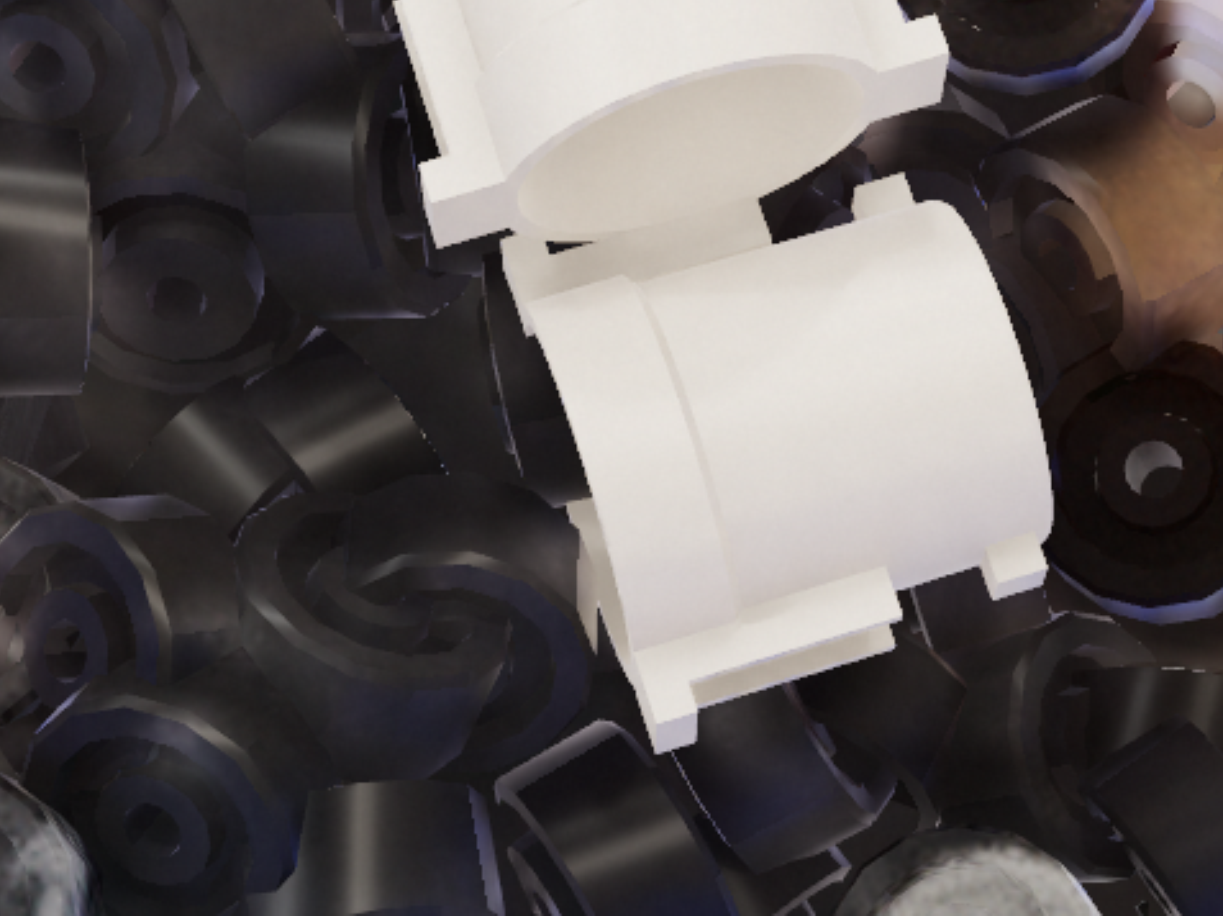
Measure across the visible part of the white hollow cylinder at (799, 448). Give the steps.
Real size: about 4.5 cm
Endpoints: (724, 205), (864, 659)
Size in pixels = sqrt((864 - 724)^2 + (659 - 205)^2) = 475 px
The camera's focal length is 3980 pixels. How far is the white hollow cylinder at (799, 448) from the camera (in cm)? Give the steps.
Distance = focal length * real size / size in pixels = 3980 * 4.5 / 475 = 37.7 cm
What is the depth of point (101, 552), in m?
0.373
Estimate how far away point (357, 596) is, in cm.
38.0
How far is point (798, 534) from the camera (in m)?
0.368
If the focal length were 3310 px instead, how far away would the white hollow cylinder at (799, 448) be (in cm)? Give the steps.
Distance = focal length * real size / size in pixels = 3310 * 4.5 / 475 = 31.4 cm
